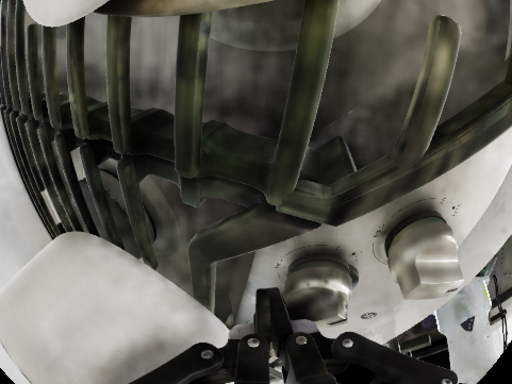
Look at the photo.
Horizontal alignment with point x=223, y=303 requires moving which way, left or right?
left
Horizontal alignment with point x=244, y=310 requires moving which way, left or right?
left
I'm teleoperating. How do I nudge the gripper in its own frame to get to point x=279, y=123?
right: 8 mm; up: 102 mm; forward: 28 mm
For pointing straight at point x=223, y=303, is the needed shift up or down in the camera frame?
down
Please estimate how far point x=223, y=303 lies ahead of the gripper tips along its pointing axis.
approximately 140 mm
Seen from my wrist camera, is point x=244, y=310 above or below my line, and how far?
down: 67 mm
